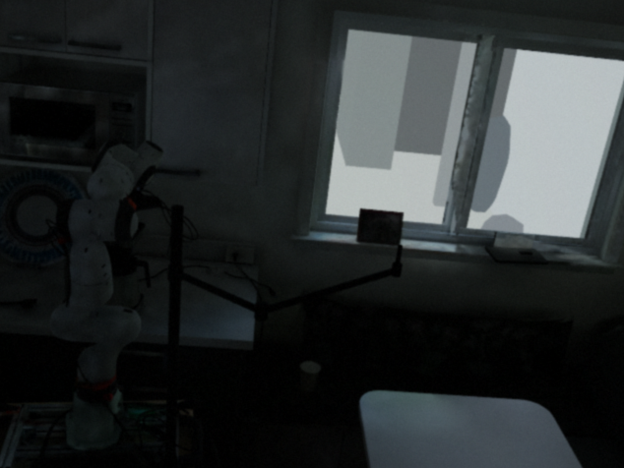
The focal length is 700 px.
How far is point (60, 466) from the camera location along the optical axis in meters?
1.957

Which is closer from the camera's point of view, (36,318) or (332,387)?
(36,318)

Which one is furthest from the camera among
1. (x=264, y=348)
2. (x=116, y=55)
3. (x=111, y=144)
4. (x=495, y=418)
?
(x=264, y=348)

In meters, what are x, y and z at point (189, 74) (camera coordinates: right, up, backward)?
(-0.429, 0.560, -2.445)

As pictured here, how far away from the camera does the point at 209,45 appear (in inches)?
94.89

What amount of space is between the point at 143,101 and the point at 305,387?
1332 mm

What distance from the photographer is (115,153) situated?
2.223 m

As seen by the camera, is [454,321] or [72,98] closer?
[72,98]

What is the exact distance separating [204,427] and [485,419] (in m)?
1.069

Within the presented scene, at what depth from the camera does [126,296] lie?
2.555 m

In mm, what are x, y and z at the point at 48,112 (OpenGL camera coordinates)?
(-935, 432, -2482)

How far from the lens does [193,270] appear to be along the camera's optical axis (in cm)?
302.3

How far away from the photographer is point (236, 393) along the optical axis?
2.661 m

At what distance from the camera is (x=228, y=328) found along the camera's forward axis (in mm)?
2614

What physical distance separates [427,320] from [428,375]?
24.4 cm

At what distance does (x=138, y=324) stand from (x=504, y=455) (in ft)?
4.292

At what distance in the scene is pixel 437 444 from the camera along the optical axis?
7.858 feet

